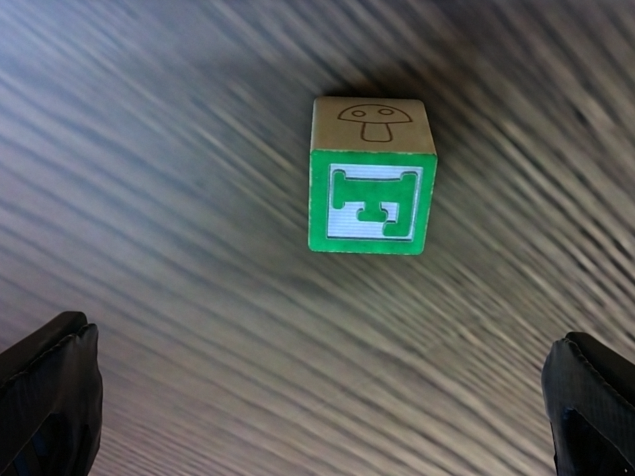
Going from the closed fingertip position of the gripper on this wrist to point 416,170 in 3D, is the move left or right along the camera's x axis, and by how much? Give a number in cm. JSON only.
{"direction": "right", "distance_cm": 2.3}

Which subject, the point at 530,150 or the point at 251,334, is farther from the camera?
the point at 251,334

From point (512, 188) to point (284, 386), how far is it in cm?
11.3

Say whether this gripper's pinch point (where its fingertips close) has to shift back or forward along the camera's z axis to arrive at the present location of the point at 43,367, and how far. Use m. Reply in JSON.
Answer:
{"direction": "back", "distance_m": 0.020}

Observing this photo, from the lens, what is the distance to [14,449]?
0.076 metres

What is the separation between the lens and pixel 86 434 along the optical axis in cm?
9.6

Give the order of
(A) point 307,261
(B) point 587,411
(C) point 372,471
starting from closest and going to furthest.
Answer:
(B) point 587,411 → (A) point 307,261 → (C) point 372,471

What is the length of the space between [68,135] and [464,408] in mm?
172

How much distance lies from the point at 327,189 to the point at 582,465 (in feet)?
0.276

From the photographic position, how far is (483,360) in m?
0.228

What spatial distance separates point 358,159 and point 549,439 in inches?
6.70

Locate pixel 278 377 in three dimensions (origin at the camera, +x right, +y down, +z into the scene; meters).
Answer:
(-0.014, 0.052, 0.236)

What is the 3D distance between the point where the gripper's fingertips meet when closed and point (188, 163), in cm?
9.8

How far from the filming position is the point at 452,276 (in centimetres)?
20.5

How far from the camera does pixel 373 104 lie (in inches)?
6.47

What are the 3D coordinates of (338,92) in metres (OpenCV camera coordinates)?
(0.006, -0.039, 0.168)

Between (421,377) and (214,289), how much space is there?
0.084 metres

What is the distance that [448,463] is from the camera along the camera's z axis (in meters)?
0.266

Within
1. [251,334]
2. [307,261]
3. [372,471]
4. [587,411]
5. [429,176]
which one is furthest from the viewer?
[372,471]

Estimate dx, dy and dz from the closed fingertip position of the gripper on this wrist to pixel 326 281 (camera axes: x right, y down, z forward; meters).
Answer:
(0.002, -0.004, 0.106)

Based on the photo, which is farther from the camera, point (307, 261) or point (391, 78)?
point (307, 261)

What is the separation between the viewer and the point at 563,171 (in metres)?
0.181

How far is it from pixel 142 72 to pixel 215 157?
3.0 cm

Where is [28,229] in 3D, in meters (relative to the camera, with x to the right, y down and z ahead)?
(-0.090, -0.003, 0.198)

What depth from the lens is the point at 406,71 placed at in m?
0.164

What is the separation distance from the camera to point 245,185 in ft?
0.612

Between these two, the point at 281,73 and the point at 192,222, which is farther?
the point at 192,222
